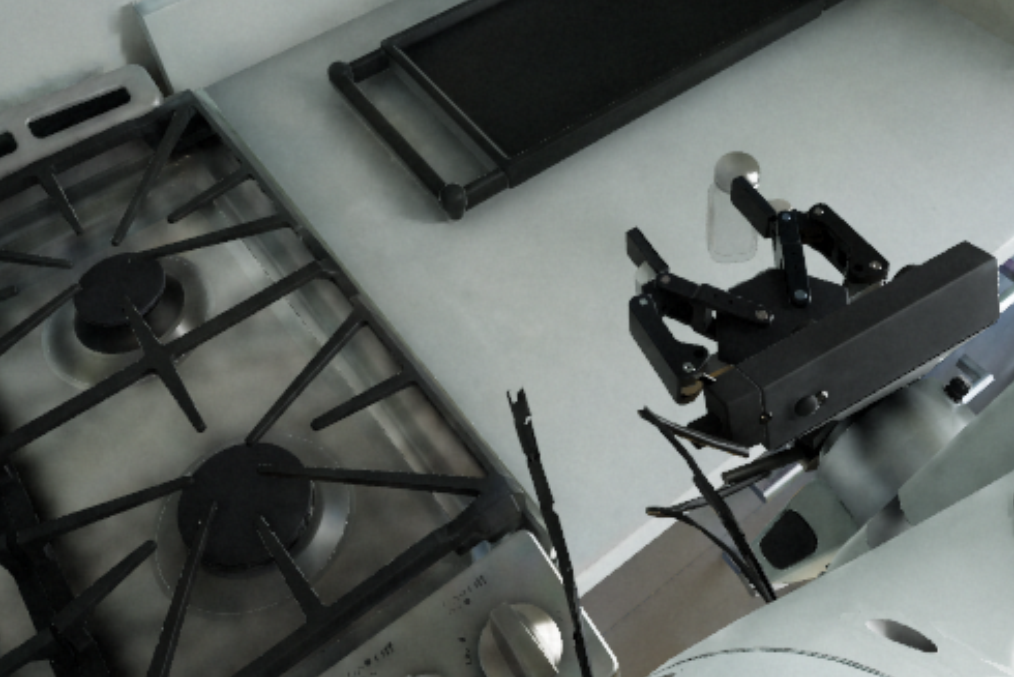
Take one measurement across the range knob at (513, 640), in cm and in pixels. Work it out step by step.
Real span: about 4.9 cm
Edge pixels: (480, 640), (560, 640)
Span in the image = 560 - 480 = 80 px
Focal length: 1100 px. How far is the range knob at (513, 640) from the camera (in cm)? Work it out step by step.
Distance from the camera = focal length * real span / span in the image = 1100 * 4.9 / 80 = 67.4 cm
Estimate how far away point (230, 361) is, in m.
0.888
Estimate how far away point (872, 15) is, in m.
1.110
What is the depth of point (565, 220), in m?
0.938
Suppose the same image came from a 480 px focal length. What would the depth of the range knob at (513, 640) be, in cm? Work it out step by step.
Distance from the camera = focal length * real span / span in the image = 480 * 4.9 / 80 = 29.4 cm
